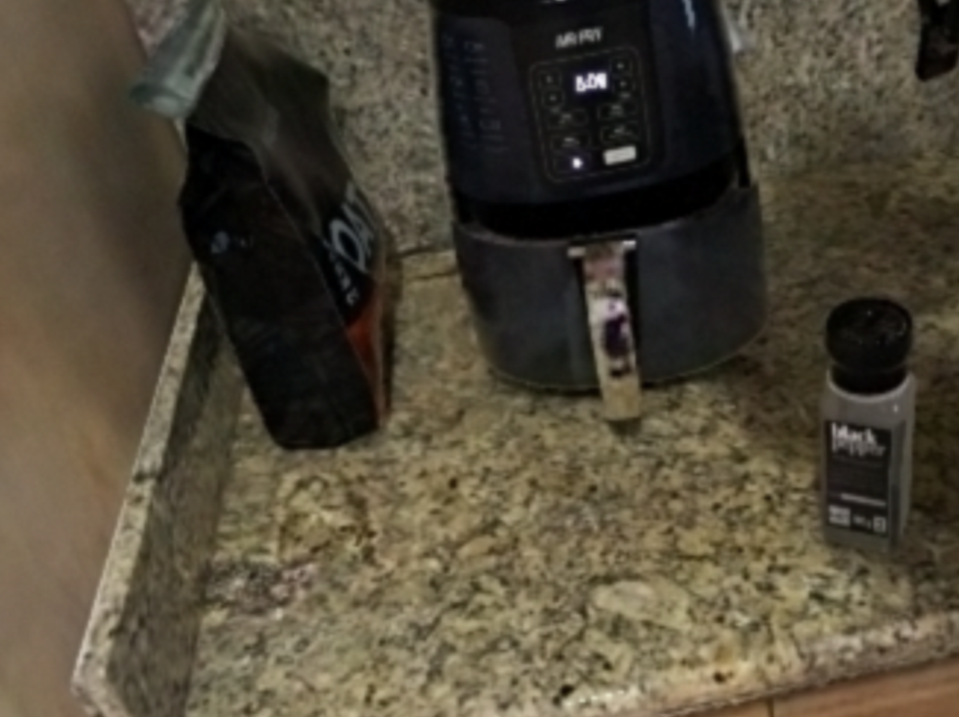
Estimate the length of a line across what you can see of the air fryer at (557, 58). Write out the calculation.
Real span ≈ 23.5 cm
Edge pixels: (429, 75), (729, 36)
Span in pixels = sqrt((729 - 429)^2 + (75 - 36)^2) = 303 px
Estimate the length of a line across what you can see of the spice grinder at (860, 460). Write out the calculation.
Real span ≈ 5.8 cm
Edge pixels: (821, 458), (911, 464)
Span in pixels = sqrt((911 - 821)^2 + (464 - 458)^2) = 90 px
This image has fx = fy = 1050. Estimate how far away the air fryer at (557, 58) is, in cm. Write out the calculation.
Depth = focal length * real span / span in pixels = 1050 * 23.5 / 303 = 81.4 cm
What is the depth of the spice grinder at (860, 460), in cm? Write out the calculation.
Depth = focal length * real span / span in pixels = 1050 * 5.8 / 90 = 67.7 cm
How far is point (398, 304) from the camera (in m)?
1.067
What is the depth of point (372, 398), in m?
0.873
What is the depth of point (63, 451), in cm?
64.6
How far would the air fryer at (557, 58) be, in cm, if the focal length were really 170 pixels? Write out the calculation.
Depth = focal length * real span / span in pixels = 170 * 23.5 / 303 = 13.2 cm
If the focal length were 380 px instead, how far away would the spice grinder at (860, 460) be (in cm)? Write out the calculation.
Depth = focal length * real span / span in pixels = 380 * 5.8 / 90 = 24.5 cm
